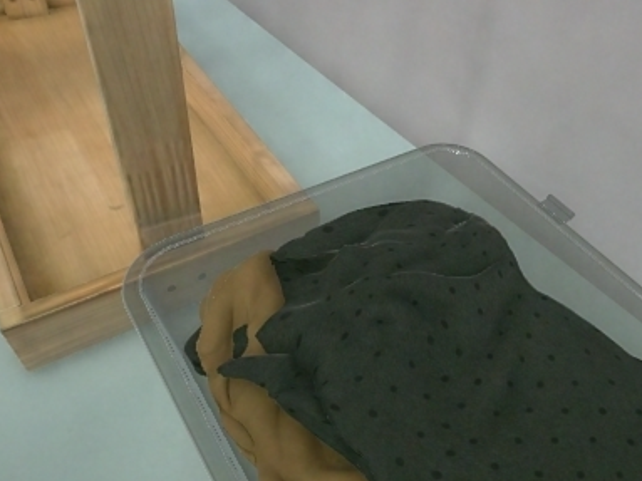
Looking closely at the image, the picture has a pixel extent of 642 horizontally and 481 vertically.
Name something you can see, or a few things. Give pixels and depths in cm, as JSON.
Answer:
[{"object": "wooden clothes rack", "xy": [82, 160], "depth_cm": 61.1}]

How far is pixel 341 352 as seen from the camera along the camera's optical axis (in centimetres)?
34.5

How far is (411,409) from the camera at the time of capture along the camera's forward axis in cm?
33.0

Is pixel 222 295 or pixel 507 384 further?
pixel 222 295

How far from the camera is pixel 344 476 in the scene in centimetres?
31.6

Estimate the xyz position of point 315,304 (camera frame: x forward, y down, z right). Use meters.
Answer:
(0.387, 0.043, -0.001)

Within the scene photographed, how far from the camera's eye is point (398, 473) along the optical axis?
301 millimetres

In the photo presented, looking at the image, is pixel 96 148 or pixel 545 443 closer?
pixel 545 443

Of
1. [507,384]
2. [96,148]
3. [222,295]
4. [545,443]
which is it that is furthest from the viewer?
[96,148]

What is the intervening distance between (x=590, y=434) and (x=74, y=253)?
1.416ft

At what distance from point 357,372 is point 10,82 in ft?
1.881

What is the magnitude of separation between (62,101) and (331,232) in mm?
390

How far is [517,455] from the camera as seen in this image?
0.312 meters

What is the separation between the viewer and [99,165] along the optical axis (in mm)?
606

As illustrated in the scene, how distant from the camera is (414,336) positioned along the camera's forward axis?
36.0cm

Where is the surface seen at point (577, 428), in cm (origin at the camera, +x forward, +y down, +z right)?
(32.2, 11.3, 15.4)

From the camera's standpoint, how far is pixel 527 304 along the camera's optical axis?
1.252 ft

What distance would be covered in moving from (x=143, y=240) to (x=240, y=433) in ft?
0.562
